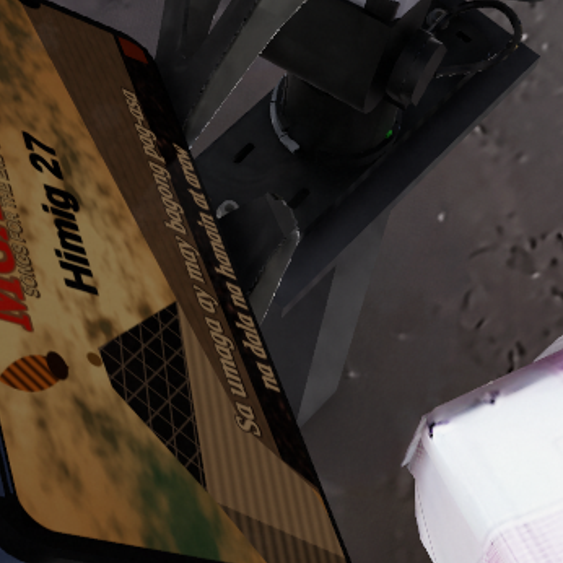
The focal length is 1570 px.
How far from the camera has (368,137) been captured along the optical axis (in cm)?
82.6

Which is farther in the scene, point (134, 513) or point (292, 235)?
point (292, 235)

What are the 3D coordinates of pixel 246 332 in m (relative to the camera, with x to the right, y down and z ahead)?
(-0.007, 0.010, 0.292)

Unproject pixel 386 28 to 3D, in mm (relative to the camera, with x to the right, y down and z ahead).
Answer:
(48, -115, 706)

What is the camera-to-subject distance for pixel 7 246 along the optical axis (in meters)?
0.262

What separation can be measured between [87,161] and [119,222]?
16 millimetres

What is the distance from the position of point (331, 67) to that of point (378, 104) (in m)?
0.071

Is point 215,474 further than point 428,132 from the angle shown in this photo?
No

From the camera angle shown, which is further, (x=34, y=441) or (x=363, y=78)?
(x=363, y=78)

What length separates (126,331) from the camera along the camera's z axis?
267 millimetres

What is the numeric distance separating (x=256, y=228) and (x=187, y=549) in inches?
3.89

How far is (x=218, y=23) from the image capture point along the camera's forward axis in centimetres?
33.7

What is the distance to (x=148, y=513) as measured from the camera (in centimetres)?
23.8

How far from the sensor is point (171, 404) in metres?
0.261

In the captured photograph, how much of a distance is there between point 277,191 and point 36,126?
1.765 ft

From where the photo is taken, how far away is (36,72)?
1.017ft

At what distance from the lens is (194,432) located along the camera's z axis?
10.23 inches

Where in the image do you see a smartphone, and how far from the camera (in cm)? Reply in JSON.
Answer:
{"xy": [155, 471], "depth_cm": 24.6}
